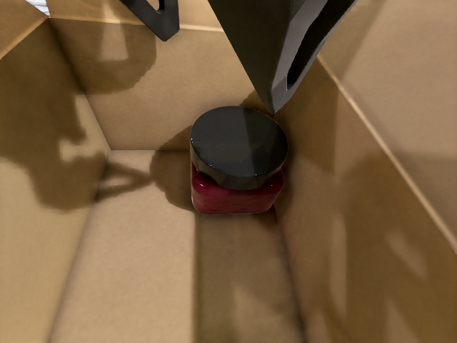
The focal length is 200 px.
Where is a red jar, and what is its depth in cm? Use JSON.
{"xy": [253, 199], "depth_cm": 18.1}
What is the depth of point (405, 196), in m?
0.081
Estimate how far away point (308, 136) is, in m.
0.153
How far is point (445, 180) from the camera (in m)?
0.074
